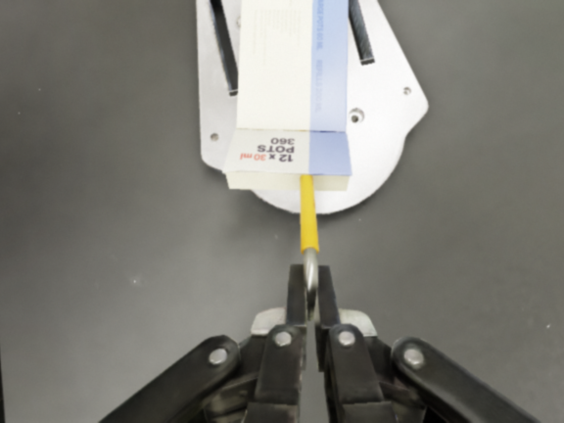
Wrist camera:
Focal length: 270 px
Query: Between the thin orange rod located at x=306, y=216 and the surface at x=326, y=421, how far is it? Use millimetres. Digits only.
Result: 201
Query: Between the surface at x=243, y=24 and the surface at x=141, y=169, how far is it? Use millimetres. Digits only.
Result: 147
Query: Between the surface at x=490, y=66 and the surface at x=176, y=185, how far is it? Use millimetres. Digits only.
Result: 301
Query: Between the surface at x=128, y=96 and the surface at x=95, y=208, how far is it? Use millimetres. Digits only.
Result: 103
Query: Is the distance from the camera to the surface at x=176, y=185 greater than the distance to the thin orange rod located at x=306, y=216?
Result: yes
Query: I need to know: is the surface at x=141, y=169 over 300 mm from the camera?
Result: no
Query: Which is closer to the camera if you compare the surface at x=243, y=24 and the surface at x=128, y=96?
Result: surface at x=243, y=24
